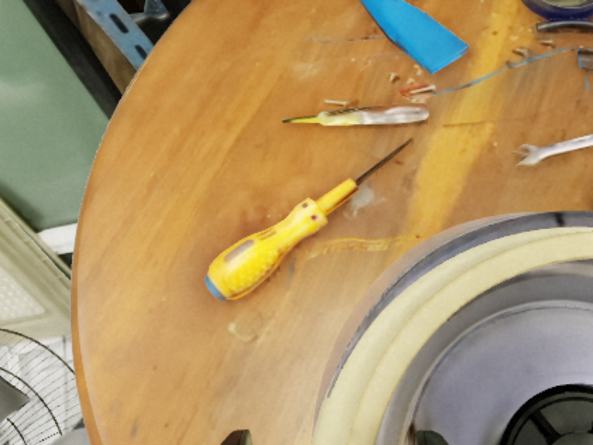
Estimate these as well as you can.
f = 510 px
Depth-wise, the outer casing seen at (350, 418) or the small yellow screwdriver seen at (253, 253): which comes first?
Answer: Going with the outer casing.
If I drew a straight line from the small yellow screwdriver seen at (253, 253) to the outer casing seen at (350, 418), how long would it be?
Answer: Estimated: 19.4 centimeters.
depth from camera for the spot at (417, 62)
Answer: Approximately 35.8 centimeters.
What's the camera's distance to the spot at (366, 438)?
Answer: The camera is 9.9 centimeters from the spot at (366, 438).
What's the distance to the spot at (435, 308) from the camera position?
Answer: Around 10.3 centimeters.
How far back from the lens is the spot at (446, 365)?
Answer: 14.0 centimeters or so.
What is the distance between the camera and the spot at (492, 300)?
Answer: About 13.0 centimeters from the camera.
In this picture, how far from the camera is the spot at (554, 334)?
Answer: It's 13.2 centimeters away.
